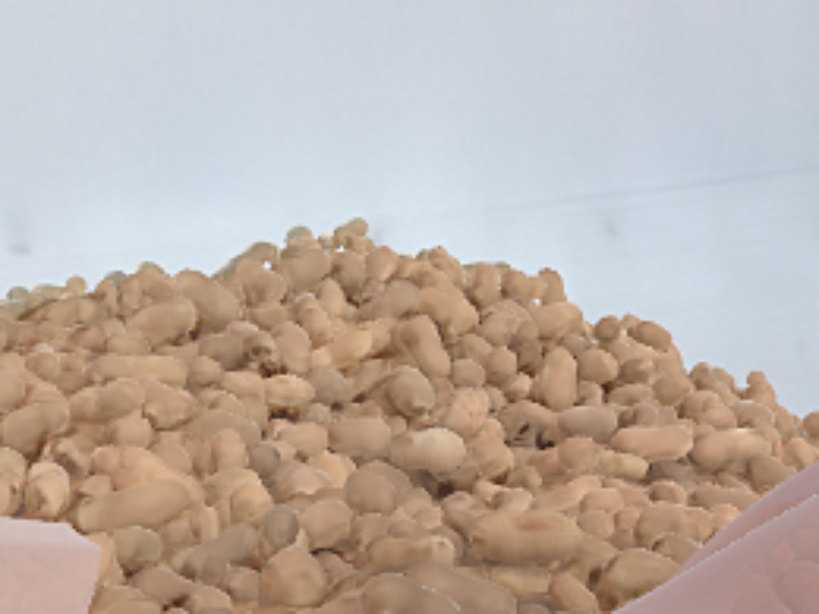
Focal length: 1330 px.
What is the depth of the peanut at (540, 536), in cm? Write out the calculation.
Physical size ≈ 3.4 cm
Edge pixels: (470, 536), (582, 536)
Size in pixels = 582 - 470 = 112 px
Distance from the camera = focal length · physical size / size in pixels = 1330 · 3.4 / 112 = 40.4 cm
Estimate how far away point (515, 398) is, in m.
0.609
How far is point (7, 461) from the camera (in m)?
0.467
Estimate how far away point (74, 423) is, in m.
0.490
